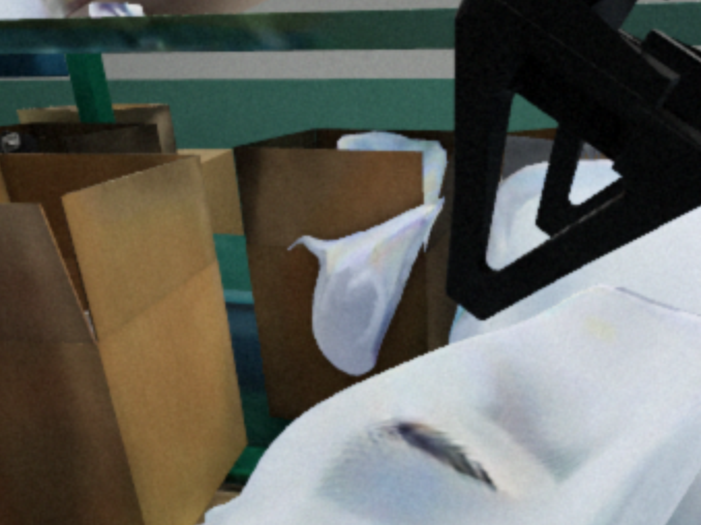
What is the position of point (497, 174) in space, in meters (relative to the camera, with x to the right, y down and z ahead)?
(0.039, -0.021, 0.155)

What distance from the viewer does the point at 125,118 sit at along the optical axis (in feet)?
3.849

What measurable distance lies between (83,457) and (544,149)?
0.447 m

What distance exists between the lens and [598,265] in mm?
382

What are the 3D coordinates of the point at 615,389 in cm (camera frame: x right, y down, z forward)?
(11.4, 5.5, 24.0)

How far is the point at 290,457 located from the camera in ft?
0.825

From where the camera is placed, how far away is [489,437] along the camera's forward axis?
25.9cm

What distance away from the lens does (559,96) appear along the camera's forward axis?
0.132 meters

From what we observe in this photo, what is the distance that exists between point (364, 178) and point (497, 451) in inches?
12.96

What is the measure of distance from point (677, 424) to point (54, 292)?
34.0 cm

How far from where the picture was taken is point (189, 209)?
51.2cm

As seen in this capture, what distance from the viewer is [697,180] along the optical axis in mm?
112

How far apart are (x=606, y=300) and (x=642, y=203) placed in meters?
0.136

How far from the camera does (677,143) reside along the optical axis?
11.2 cm
